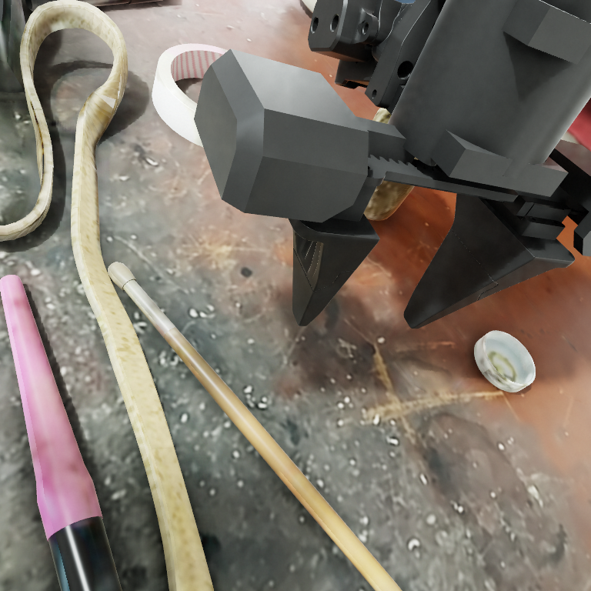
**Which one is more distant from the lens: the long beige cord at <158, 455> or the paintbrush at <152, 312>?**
paintbrush

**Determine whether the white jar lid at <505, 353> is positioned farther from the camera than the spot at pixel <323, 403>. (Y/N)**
Y

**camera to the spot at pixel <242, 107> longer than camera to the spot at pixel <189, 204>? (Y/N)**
N

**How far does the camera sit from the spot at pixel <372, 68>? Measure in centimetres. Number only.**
20.4

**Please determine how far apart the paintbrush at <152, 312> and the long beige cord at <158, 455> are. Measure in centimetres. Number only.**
7.1

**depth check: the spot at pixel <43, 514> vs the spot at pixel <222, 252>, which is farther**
spot at pixel <222, 252>

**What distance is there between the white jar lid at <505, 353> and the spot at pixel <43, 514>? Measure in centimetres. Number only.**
28.1

